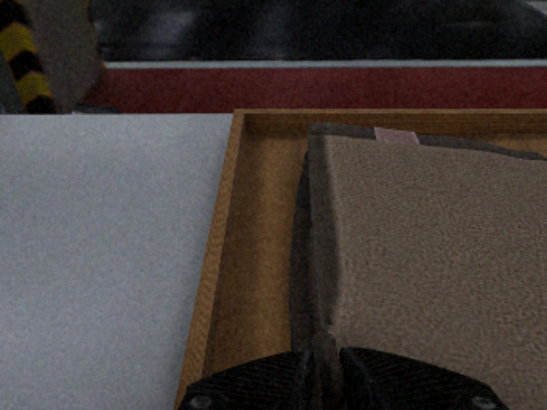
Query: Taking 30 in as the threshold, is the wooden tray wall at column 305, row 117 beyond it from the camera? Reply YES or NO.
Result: NO
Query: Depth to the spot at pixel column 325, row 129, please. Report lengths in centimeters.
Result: 29.8 cm from the camera.
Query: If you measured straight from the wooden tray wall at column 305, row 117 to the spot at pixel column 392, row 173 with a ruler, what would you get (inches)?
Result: approx 4.5 in
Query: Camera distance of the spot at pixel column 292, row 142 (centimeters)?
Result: 35.3 cm.
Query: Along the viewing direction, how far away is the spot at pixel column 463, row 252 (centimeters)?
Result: The depth is 21.5 cm.
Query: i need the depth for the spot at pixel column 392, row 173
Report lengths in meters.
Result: The spot at pixel column 392, row 173 sits about 0.262 m away.
